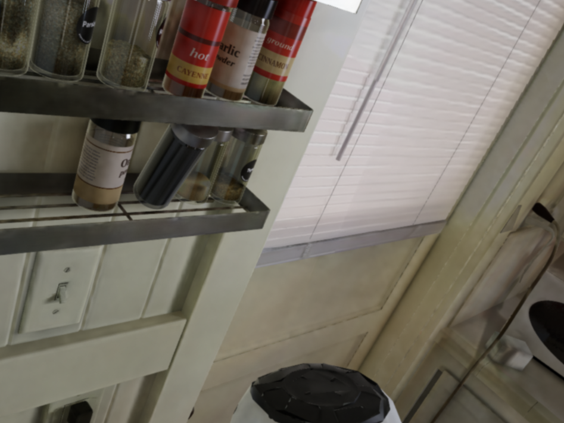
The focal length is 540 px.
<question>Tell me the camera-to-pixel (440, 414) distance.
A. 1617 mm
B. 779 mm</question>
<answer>A</answer>
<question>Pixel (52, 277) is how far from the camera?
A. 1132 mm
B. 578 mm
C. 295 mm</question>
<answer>B</answer>
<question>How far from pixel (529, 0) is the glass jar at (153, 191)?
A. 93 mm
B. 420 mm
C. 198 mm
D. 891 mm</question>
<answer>D</answer>
